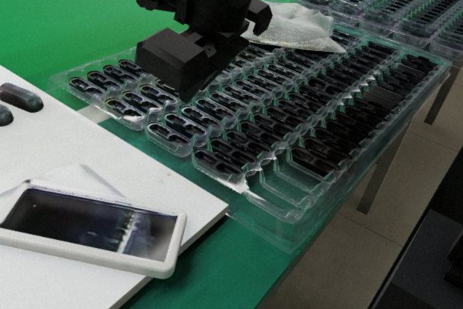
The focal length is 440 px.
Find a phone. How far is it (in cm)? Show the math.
Pixel: (118, 227)
Edge pixels: (2, 208), (180, 245)
Apparent size = sqrt((180 - 2)**2 + (245 - 208)**2) = 182 px
Actual size ~ 16.7 cm
Distance = focal length * actual size / apparent size = 440 * 16.7 / 182 = 40.4 cm
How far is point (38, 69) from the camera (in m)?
0.67
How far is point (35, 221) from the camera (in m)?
0.41
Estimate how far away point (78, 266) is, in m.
0.38
